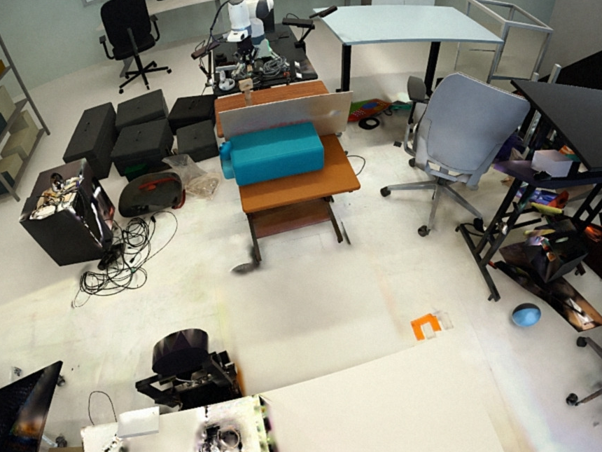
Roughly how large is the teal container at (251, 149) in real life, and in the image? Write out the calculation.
True size ≈ 45.9 cm
Edge pixels: (221, 164), (321, 143)
Size in the image = sqrt((321 - 221)^2 + (164 - 143)^2) = 102 px
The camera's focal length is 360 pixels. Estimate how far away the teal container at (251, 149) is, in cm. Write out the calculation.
Depth = focal length * true size / size in the image = 360 * 45.9 / 102 = 162.0 cm
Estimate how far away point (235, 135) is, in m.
1.580
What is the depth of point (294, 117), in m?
1.568
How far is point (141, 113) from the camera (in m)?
2.579
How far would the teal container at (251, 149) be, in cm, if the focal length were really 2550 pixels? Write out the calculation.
Depth = focal length * true size / size in the image = 2550 * 45.9 / 102 = 1147.5 cm
